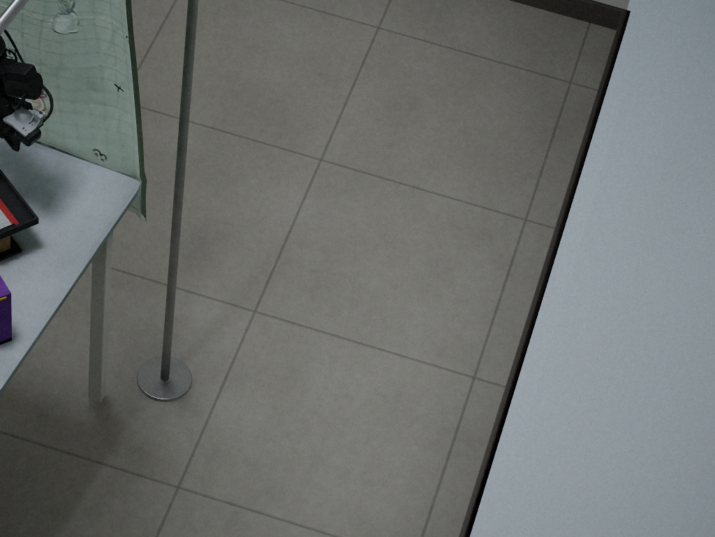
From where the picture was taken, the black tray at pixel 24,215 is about 4.35m away.
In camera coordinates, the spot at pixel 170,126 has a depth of 5.77m.
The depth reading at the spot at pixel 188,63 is 4.34m.
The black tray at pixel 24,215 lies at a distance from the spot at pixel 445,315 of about 1.45m.
